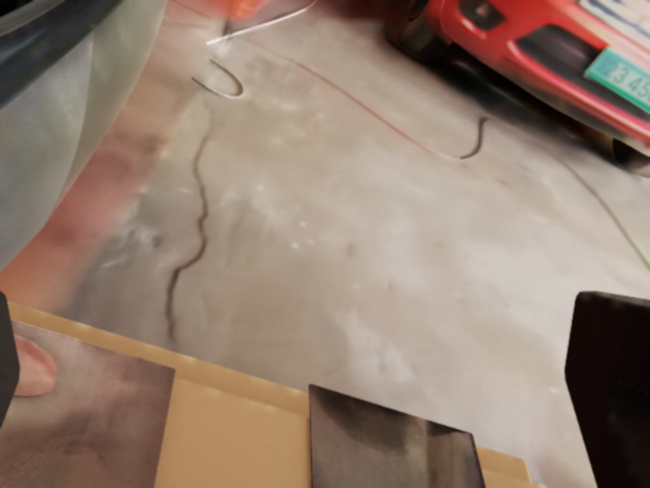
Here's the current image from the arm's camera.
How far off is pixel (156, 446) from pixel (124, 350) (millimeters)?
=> 75 mm
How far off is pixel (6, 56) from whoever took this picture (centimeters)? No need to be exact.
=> 76 cm
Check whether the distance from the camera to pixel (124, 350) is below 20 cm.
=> no
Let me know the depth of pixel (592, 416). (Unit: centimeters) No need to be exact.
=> 9 cm
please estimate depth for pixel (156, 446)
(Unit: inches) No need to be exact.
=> 10 in
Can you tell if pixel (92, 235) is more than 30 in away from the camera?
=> yes
